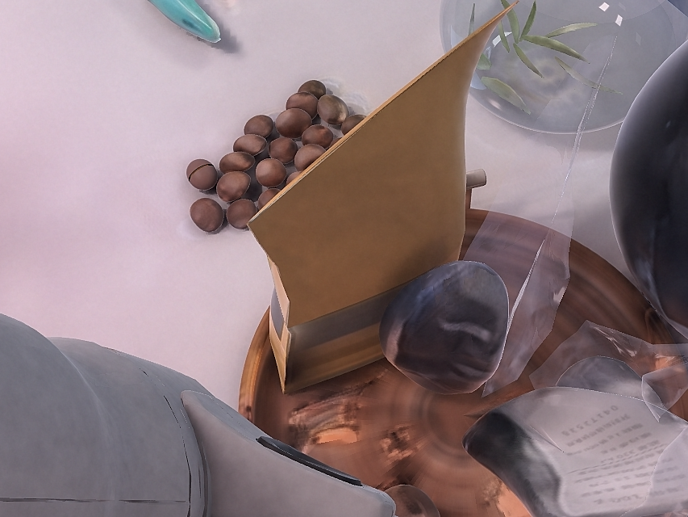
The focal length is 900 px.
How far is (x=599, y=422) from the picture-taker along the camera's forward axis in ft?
1.638

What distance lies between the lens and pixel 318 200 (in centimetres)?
41.1

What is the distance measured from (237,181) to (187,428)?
1.391ft

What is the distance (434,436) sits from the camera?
22.55 inches

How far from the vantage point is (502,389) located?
58.8cm

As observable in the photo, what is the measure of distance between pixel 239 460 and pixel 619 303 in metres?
0.422

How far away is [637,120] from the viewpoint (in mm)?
543

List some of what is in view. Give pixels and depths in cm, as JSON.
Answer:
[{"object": "tan paper bag", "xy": [328, 219], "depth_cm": 42.7}, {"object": "chestnut", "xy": [331, 105], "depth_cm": 68.5}, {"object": "clear plastic bag", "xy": [623, 373], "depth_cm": 50.5}]

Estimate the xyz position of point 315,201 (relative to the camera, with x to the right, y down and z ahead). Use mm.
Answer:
(-13, -26, 410)

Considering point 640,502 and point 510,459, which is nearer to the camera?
point 640,502

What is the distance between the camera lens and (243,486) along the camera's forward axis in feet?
0.798

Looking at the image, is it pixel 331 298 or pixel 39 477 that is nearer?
pixel 39 477

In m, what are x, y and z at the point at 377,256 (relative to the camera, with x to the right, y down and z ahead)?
(0.018, -0.001, 0.478)

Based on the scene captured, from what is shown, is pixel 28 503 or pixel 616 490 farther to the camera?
pixel 616 490

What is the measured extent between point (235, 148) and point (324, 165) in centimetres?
28.7

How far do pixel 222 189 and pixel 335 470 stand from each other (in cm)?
41.7

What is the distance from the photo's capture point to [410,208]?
466 millimetres

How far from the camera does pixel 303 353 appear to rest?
54.0cm
